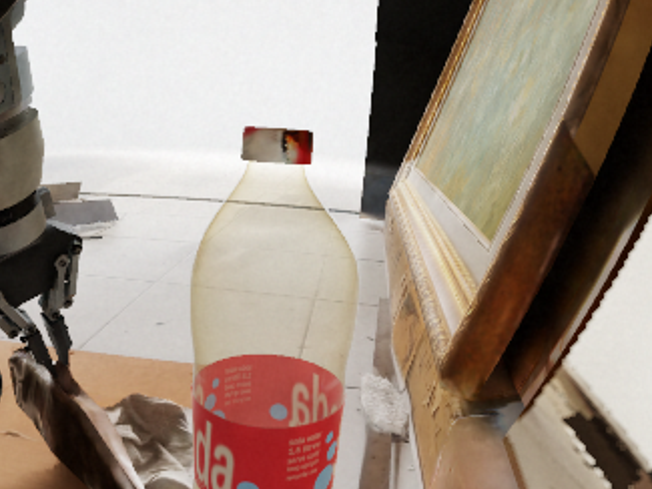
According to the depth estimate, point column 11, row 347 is 61 centimetres from the camera.
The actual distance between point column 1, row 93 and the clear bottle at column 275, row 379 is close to 19 centimetres.
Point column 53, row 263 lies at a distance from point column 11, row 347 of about 41 centimetres.
